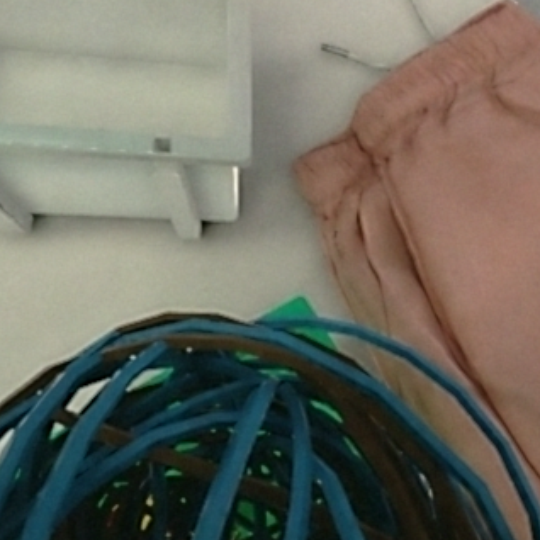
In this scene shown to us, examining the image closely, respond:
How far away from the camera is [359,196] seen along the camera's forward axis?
0.255 meters

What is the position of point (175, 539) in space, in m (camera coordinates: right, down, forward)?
(-0.015, 0.049, 0.072)

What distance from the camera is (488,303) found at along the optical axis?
0.752 feet

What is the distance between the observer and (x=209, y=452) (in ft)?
0.215

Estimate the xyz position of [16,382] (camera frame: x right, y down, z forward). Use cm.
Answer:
(-12.4, 6.4, 23.5)

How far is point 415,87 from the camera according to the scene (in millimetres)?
265

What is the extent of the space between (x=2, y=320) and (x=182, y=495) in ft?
0.692

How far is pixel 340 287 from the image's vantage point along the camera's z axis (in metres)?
0.237

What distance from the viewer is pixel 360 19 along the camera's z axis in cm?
32.7

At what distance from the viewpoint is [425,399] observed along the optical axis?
19.4 centimetres

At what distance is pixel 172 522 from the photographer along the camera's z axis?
9.9cm
